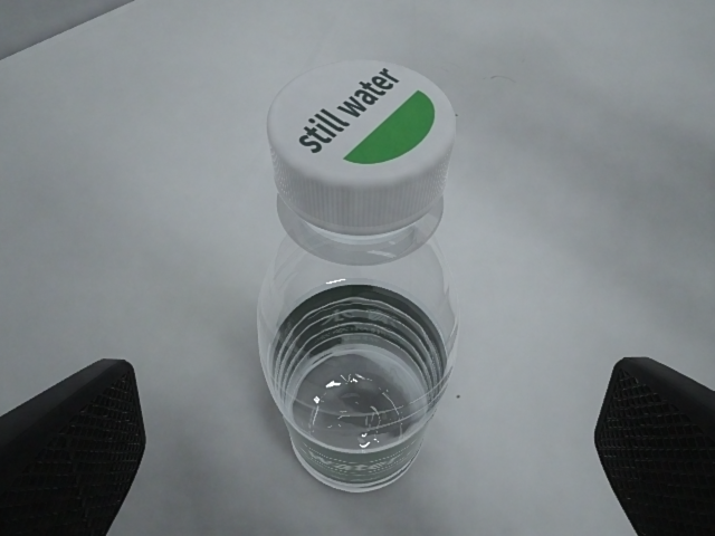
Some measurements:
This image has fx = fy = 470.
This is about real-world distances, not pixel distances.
point [556, 389]–point [407, 29] distance	33.1 cm
point [569, 477] depth (from camera)	21.4 cm
sensor-to-white bottle cap near [373, 163] distance	7.0 cm
point [38, 297] vs point [407, 29] closest	Point [38, 297]
range to point [190, 188]	31.1 cm
lens-to-point [556, 389] distance	23.7 cm
the white bottle cap near [373, 163] / point [38, 297] distance	26.8 cm
